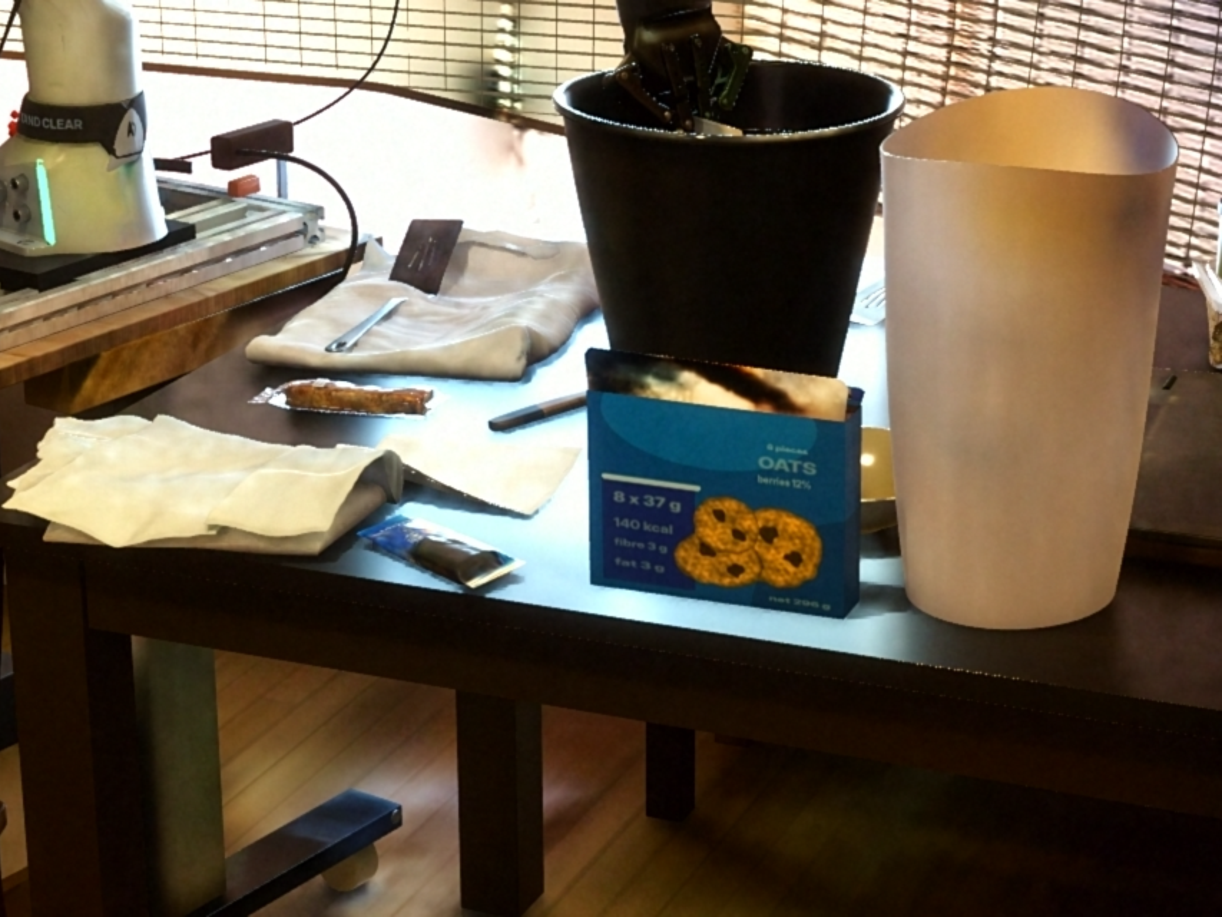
| length (the white translucent bin) (m) | 0.38 |
| camera-to-white paper napkin distance (m) | 2.36 |
| the small blue cardboard box real width (m) | 0.19 |
